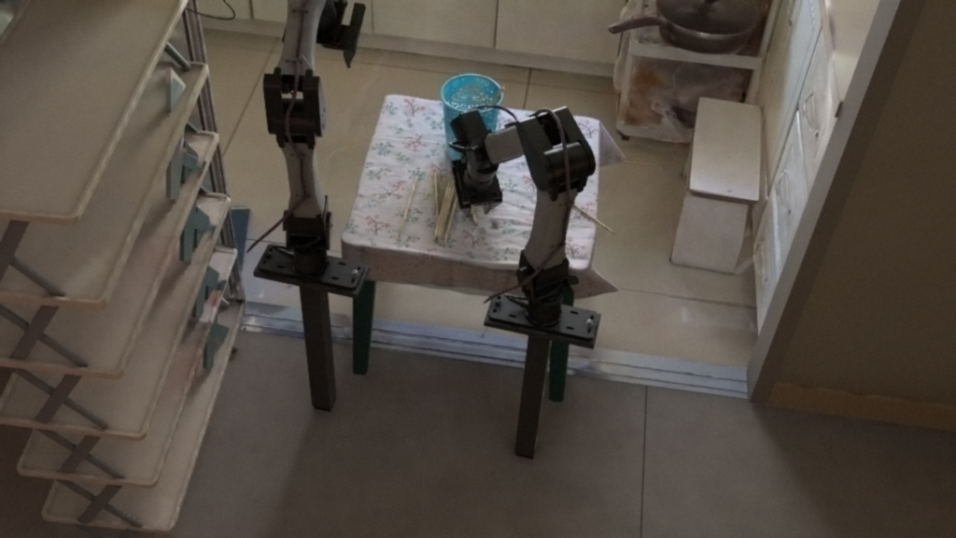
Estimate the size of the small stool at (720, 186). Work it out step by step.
Physical size ≈ 43.9 cm
Edge pixels: (706, 268), (735, 101)
Apparent size = √((735 − 706)² + (268 − 101)²) = 169 px
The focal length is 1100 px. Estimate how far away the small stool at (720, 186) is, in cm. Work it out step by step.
Depth = focal length × physical size / apparent size = 1100 × 43.9 / 169 = 285.7 cm
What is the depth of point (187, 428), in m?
2.201
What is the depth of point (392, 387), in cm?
250.2
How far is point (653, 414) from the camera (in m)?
2.484
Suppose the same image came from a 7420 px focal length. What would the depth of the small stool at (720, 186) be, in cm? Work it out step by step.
Depth = focal length × physical size / apparent size = 7420 × 43.9 / 169 = 1927.4 cm
